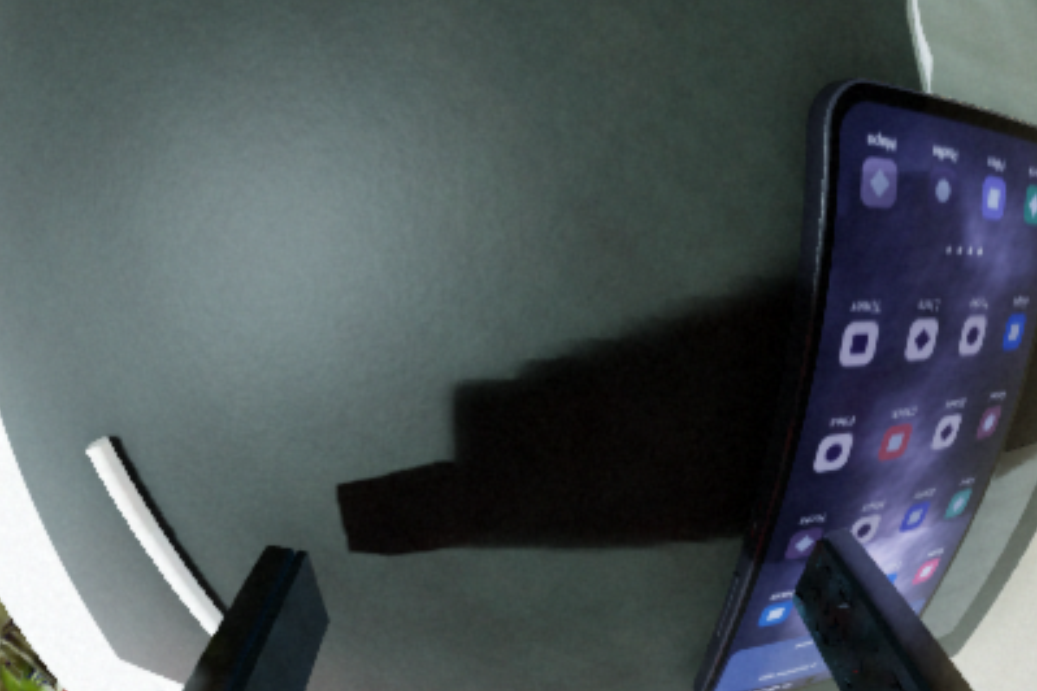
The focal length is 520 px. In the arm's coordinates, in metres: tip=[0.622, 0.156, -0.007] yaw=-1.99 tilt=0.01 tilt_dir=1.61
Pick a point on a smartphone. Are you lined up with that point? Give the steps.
Smartphone: pixel (929, 326)
Spot straight below the gripper: (563, 537)
Offset right in the image ≈ 0.070 m
Offset up in the image ≈ 0.049 m
Image right, in the arm's axes = (cos(yaw), sin(yaw)) = (cos(-1.99), sin(-1.99)) = (-0.407, -0.913)
Image up, in the arm's axes = (-sin(yaw), cos(yaw)) = (0.913, -0.407)
Move = offset right × image right + offset up × image up = 0.070 × (-0.407, -0.913) + 0.049 × (0.913, -0.407) = (0.016, -0.084) m
Target = tip + move = (0.622, 0.156) + (0.016, -0.084) = (0.638, 0.072) m
Distance to move = √(0.016² + (-0.084)²) = 0.086 m
Lined up (within 0.02 m)? 0.086 ≥ 0.02, so no
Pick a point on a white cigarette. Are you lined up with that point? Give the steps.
White cigarette: pixel (159, 546)
Spot straight below the gripper: (563, 537)
Offset right in the image ≈ -0.100 m
Offset up in the image ≈ -0.013 m
Image right, in the arm's axes = (cos(yaw), sin(yaw)) = (cos(-1.99), sin(-1.99)) = (-0.407, -0.913)
Image up, in the arm's axes = (-sin(yaw), cos(yaw)) = (0.913, -0.407)
Move = offset right × image right + offset up × image up = -0.100 × (-0.407, -0.913) + (-0.013) × (0.913, -0.407) = (0.029, 0.097) m
Target = tip + move = (0.622, 0.156) + (0.029, 0.097) = (0.651, 0.253) m
Distance to move = √(0.029² + 0.097²) = 0.101 m
Lined up (within 0.02 m)? 0.101 ≥ 0.02, so no
